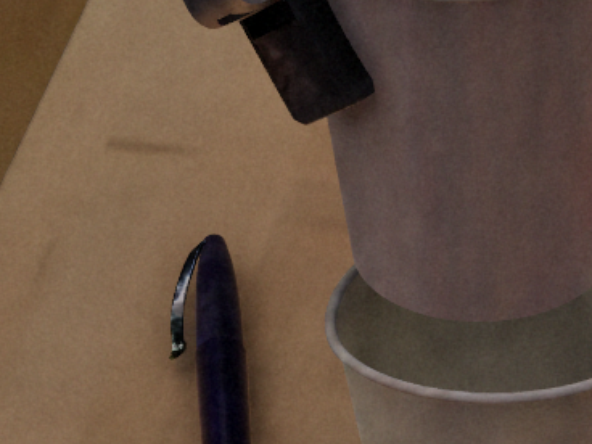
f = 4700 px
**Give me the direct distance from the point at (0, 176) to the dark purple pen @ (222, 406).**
2 feet

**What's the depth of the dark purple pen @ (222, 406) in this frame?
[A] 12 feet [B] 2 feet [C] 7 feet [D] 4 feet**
[D]

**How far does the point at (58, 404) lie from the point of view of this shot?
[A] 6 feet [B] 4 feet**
[B]

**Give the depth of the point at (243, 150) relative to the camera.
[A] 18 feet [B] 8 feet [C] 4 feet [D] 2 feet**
[C]

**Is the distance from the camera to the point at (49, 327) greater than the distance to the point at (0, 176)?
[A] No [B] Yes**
[A]

